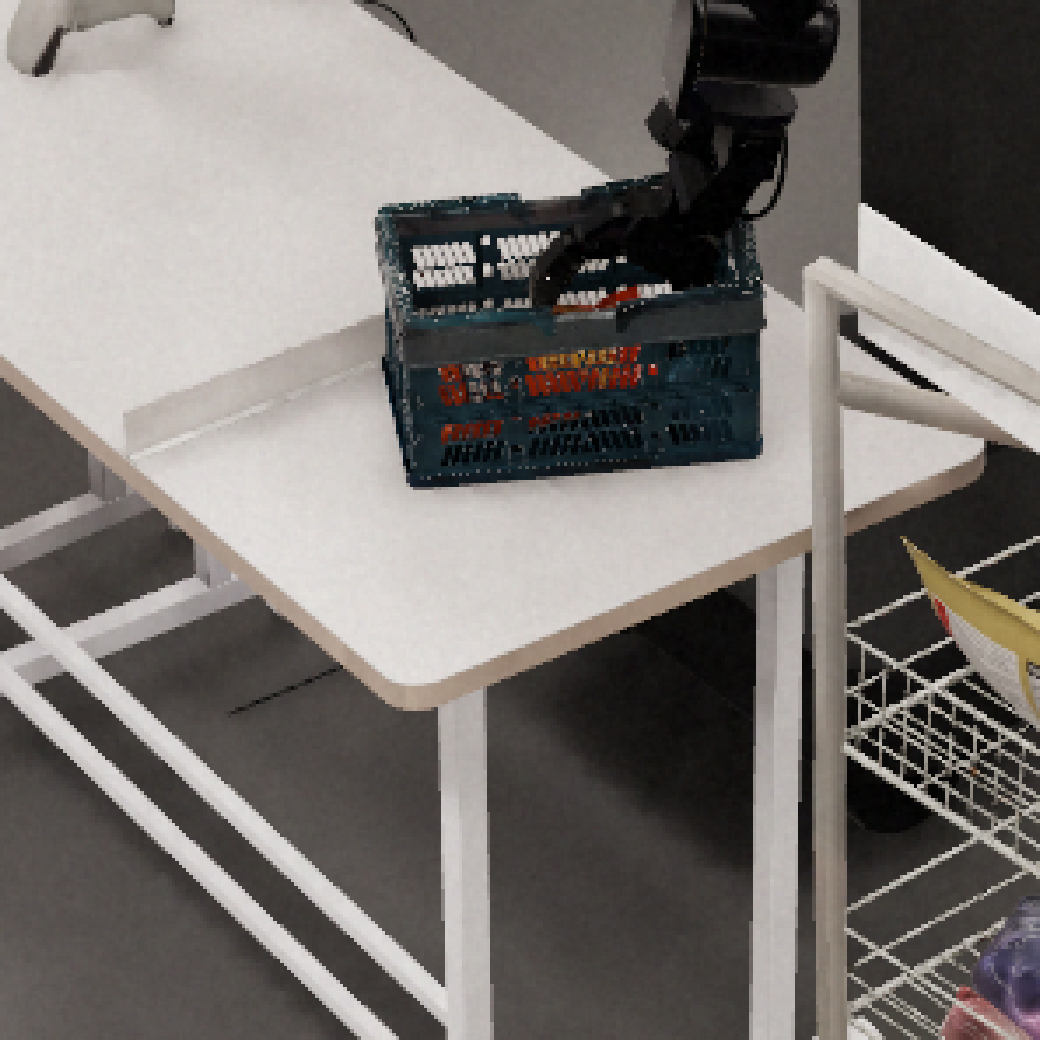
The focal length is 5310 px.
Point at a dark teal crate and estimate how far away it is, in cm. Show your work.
Location: (677, 425)
Endpoints: (385, 345), (763, 311)
Size in the image = √((763 - 385)² + (345 - 311)²) = 380 px
Actual size ≈ 31.1 cm
Distance = focal length × actual size / size in the image = 5310 × 31.1 / 380 = 434.6 cm
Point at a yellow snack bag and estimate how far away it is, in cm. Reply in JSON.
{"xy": [999, 646], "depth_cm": 365.1}
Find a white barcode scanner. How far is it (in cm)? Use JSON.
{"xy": [29, 40], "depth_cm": 503.9}
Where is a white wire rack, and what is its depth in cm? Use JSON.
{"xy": [999, 397], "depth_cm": 349.5}
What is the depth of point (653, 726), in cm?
540.8
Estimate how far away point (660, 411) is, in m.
4.402
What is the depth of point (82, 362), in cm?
462.0
